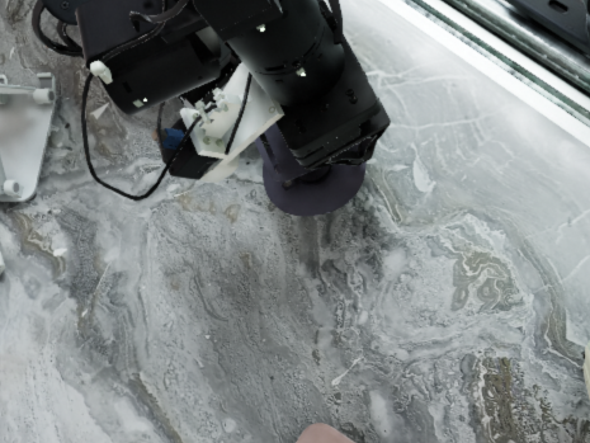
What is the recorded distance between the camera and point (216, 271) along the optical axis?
27.18 inches

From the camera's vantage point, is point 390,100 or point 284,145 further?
point 390,100

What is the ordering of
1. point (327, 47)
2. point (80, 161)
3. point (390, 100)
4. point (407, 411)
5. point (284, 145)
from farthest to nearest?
point (80, 161), point (390, 100), point (284, 145), point (407, 411), point (327, 47)

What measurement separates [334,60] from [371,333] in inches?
8.06

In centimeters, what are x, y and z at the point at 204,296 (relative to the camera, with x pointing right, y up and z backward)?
(-7.1, -5.9, -68.6)

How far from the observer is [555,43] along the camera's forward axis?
0.677 m

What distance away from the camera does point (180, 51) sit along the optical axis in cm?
49.3

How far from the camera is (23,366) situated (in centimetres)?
70.9

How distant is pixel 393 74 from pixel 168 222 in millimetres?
220

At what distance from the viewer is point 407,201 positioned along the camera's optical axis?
0.665m

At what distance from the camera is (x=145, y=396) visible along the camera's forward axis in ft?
2.202

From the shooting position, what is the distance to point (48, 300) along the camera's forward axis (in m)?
0.724

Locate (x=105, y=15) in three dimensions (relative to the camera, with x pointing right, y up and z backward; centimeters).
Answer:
(-10.6, 11.5, -48.9)

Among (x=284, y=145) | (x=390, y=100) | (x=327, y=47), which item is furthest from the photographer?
(x=390, y=100)

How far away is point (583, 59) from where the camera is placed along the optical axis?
2.186 ft

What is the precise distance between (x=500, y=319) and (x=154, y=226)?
11.33 inches

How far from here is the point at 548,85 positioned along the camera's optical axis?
68.6 centimetres

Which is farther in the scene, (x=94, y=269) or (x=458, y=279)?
(x=94, y=269)

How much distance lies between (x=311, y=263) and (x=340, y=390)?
0.328 feet

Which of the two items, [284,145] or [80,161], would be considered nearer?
[284,145]

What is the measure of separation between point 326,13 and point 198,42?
3.48 inches

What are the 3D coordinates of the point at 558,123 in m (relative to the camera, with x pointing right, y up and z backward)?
(0.202, 0.075, -0.673)

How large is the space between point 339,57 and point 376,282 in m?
0.178
